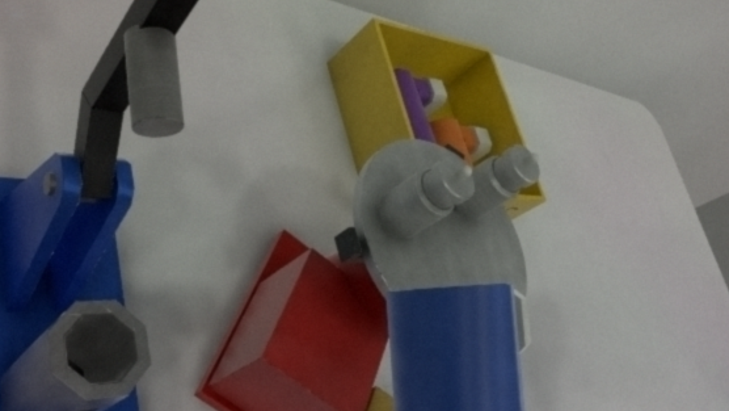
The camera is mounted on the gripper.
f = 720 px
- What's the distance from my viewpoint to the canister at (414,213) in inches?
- 11.8 inches
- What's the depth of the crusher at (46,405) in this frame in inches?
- 10.1 inches
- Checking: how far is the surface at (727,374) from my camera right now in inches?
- 26.8 inches
